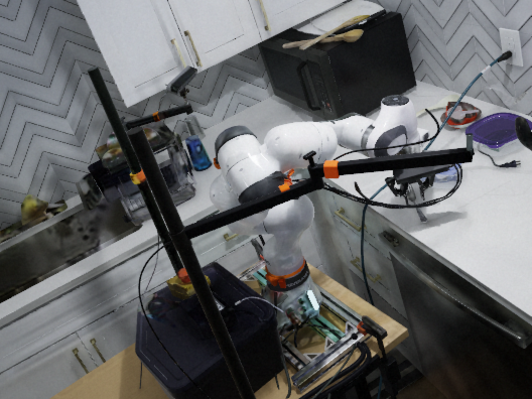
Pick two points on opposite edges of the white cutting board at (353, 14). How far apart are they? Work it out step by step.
Physical size ≈ 25.5 cm
Edge pixels: (318, 30), (377, 4)
Apparent size = √((377 - 318)² + (30 - 4)²) = 64 px
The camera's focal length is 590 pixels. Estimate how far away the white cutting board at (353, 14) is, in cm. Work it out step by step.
Distance = focal length × physical size / apparent size = 590 × 25.5 / 64 = 235.1 cm
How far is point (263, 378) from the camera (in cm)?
161.2
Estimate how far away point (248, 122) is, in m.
2.683
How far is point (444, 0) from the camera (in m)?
2.059
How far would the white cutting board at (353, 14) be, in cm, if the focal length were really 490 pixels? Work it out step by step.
Distance = focal length × physical size / apparent size = 490 × 25.5 / 64 = 195.2 cm
